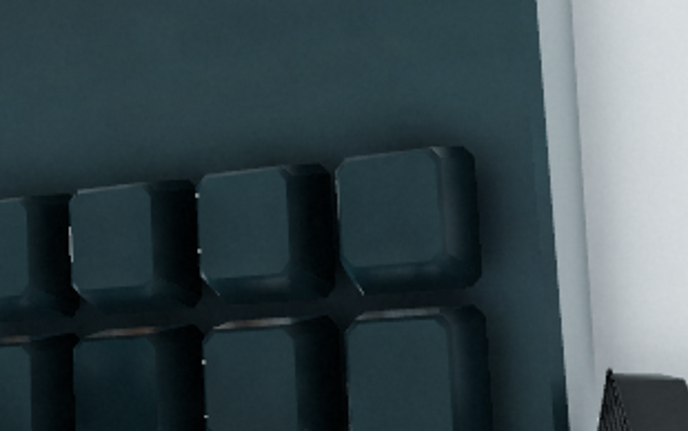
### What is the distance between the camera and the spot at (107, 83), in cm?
16.9 cm

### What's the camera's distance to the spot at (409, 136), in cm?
15.1 cm

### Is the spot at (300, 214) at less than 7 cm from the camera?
no

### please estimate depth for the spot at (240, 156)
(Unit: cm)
16.0 cm

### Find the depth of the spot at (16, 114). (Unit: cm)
17.4 cm

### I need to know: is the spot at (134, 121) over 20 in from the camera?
no

